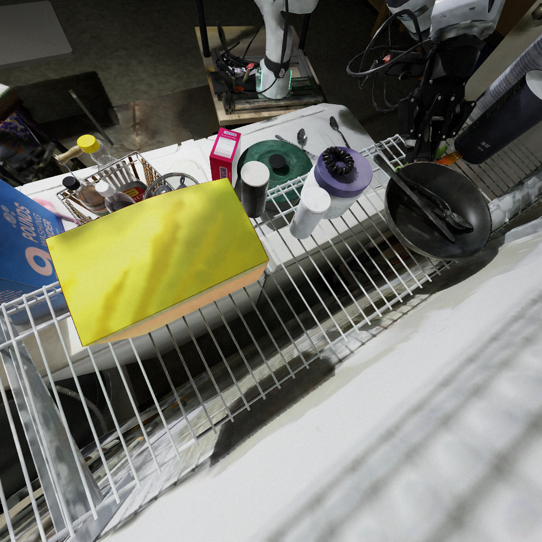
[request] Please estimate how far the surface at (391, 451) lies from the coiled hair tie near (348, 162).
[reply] 33.4 cm
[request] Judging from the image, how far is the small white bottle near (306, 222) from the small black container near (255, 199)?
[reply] 8.4 cm
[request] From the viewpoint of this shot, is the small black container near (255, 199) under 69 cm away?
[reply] yes
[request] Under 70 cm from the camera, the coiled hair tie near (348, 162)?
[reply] yes
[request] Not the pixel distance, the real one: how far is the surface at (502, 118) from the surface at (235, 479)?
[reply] 71.2 cm
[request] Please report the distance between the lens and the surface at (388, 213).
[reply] 36.8 cm
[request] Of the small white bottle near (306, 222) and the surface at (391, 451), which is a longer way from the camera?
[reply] the small white bottle near (306, 222)
